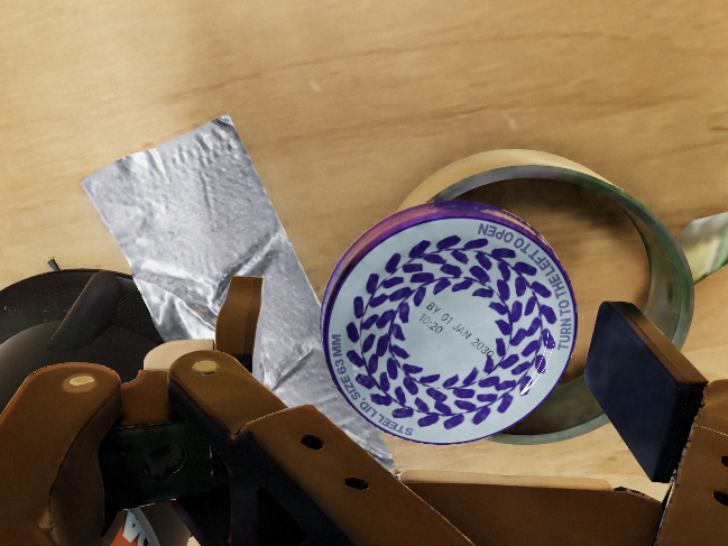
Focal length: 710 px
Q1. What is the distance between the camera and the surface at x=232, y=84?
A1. Around 7.7 in

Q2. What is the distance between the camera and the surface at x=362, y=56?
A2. Around 7.5 in

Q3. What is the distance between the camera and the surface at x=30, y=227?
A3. Around 8.3 in

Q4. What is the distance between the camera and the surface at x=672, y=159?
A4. Around 7.9 in

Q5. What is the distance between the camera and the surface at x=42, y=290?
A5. Around 8.4 in

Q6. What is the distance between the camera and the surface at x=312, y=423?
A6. Around 3.8 in

